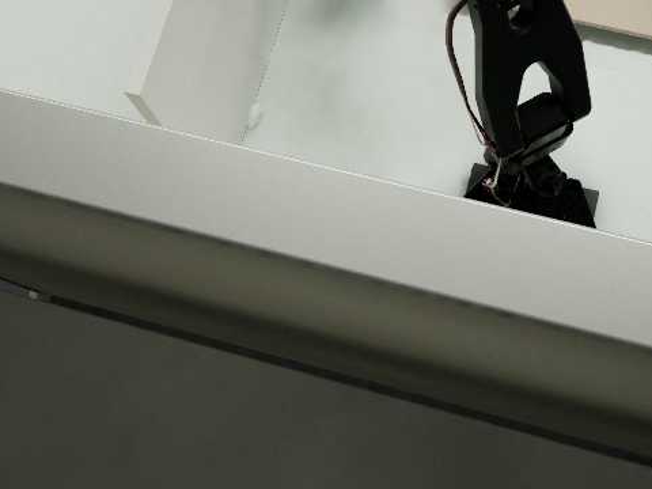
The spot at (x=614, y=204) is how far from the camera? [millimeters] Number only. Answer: 659
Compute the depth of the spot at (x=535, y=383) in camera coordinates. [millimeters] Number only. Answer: 586
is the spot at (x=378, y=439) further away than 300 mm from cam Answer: yep
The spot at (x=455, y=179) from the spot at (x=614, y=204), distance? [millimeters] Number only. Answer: 128
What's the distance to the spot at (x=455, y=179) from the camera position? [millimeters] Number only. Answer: 670
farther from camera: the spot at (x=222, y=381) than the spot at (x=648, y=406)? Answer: yep
